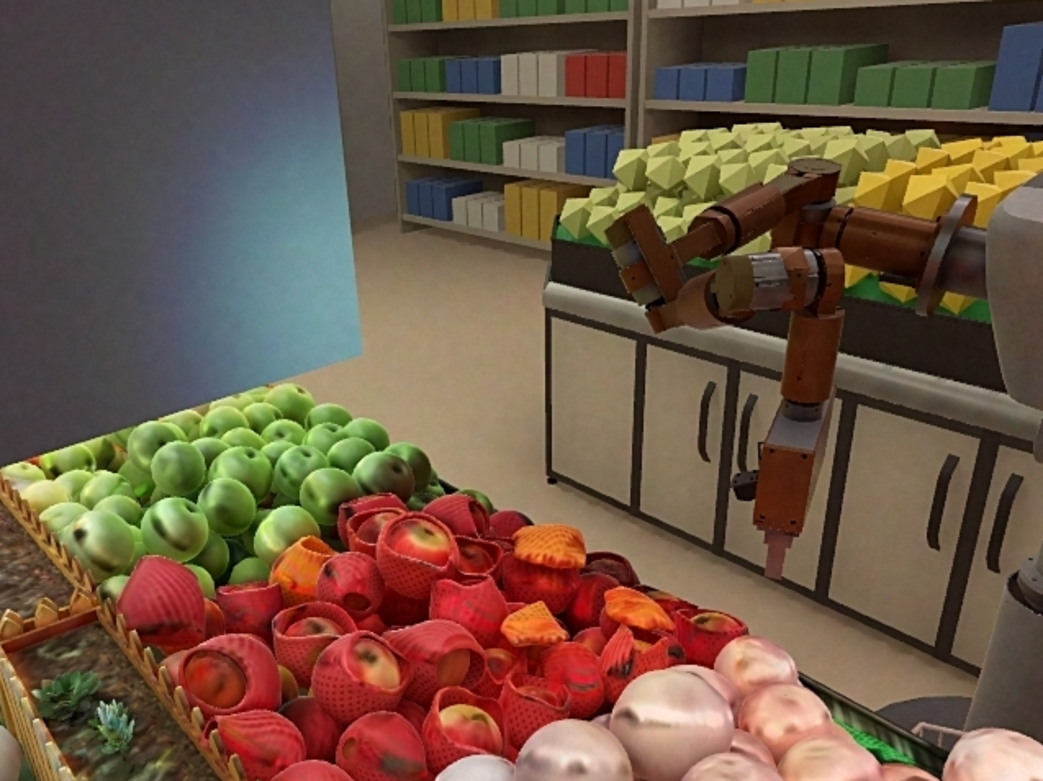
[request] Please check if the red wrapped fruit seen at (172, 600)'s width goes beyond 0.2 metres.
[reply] no
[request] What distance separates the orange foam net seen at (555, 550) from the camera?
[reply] It's about 1.041 metres away.
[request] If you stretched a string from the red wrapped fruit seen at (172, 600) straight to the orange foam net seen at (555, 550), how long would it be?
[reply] ~0.413 metres
